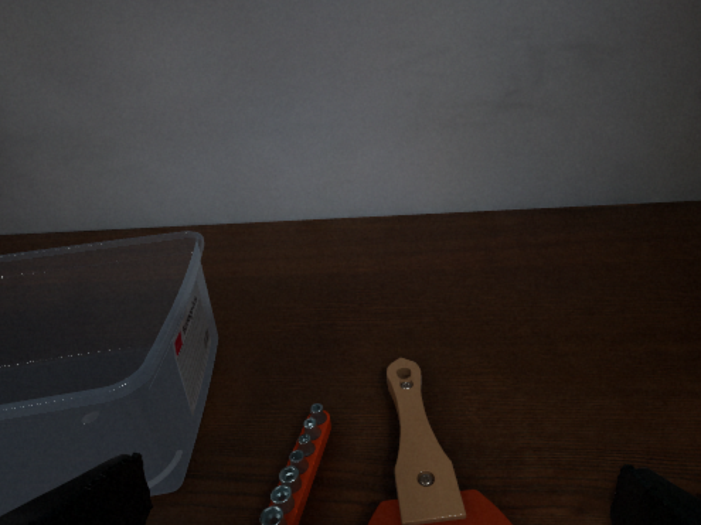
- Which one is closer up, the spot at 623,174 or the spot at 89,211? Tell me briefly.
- That would be the spot at 623,174.
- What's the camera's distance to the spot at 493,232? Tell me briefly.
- 54.4 centimeters from the camera.
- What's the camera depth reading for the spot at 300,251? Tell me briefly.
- Roughly 55.6 centimeters.
